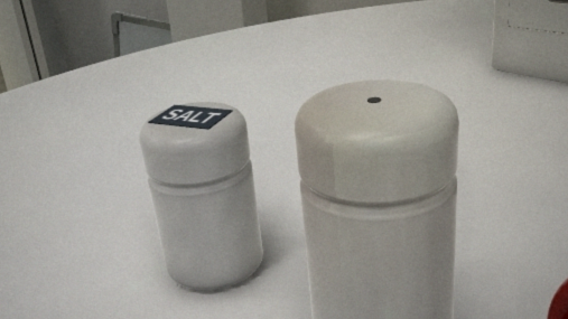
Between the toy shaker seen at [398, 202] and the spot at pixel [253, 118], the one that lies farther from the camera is the spot at pixel [253, 118].
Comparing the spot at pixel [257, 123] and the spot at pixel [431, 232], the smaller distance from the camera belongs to the spot at pixel [431, 232].
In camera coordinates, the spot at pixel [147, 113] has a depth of 15.7 in.
